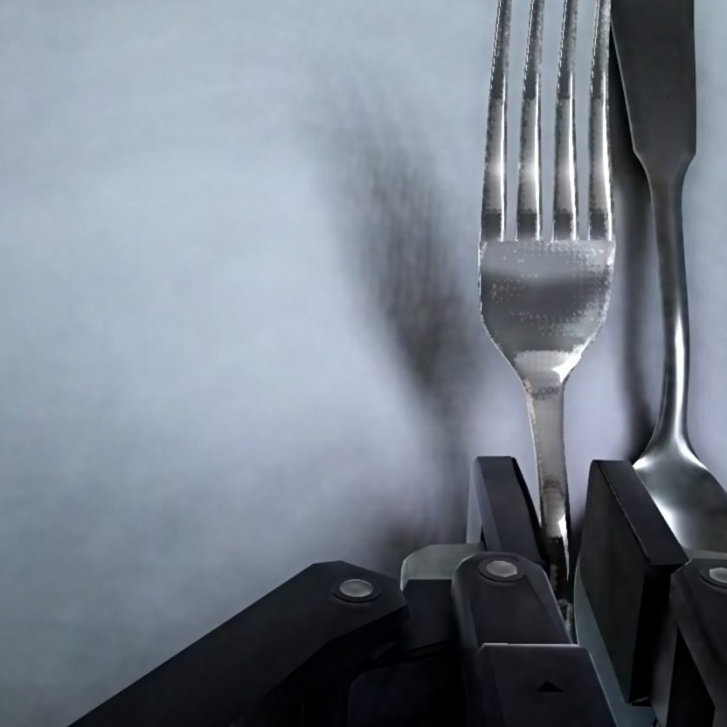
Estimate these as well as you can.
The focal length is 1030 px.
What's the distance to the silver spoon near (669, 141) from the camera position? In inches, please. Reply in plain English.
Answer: Estimated at 8.4 inches.
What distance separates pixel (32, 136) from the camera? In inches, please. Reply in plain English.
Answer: 8.6 inches.
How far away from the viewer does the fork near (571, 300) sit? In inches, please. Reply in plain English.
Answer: Close to 6.9 inches.
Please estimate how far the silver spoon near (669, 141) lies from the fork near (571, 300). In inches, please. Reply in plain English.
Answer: The distance is about 2.3 inches.
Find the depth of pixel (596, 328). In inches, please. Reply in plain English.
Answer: Somewhere near 6.9 inches.
